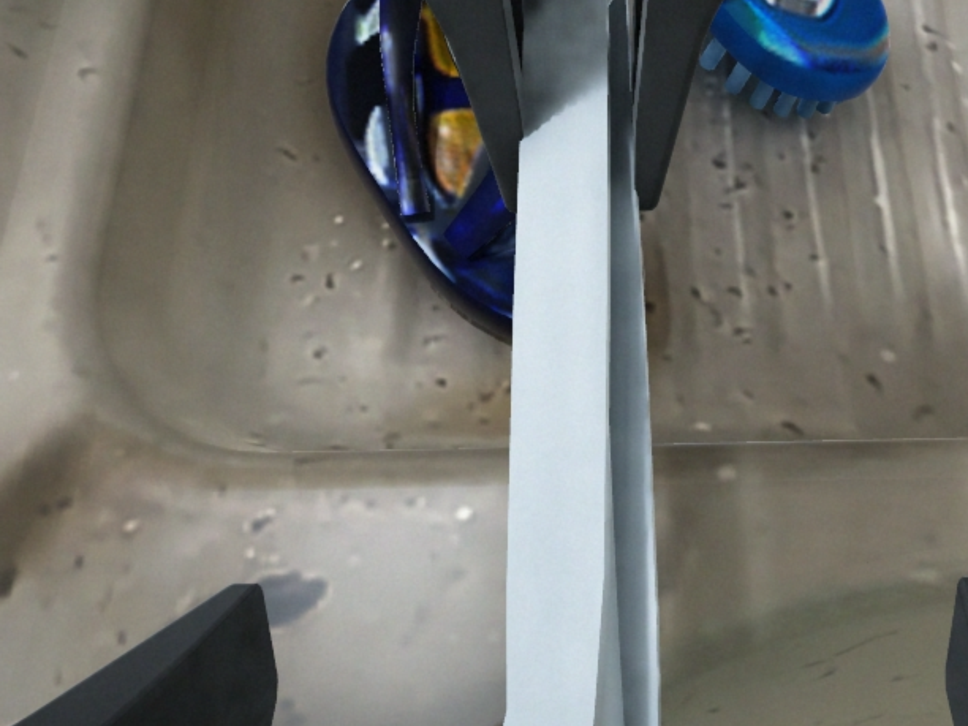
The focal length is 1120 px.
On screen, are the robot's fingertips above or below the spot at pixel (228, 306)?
below
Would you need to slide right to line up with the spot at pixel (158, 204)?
no
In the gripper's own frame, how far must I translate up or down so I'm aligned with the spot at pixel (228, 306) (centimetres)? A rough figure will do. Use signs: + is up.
-5
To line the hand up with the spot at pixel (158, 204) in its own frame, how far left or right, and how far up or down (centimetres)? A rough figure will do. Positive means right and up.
-11, -2
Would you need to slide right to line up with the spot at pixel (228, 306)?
no
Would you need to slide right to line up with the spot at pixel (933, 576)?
yes
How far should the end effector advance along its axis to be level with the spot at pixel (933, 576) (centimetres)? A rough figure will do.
8
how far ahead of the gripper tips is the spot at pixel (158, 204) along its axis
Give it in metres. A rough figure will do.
0.17
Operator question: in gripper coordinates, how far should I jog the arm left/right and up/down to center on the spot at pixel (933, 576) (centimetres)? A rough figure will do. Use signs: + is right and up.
6, -6
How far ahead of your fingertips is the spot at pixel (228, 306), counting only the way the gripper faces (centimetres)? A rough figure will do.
17
